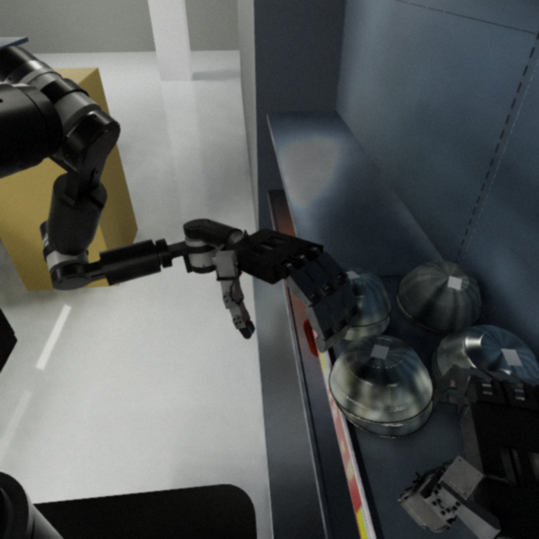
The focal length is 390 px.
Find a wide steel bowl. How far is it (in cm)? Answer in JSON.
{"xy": [365, 384], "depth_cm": 55.8}
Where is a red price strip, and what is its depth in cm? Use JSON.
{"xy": [363, 520], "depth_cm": 49.3}
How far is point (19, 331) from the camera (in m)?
1.945
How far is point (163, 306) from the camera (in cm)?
208.5
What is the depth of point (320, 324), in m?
0.602
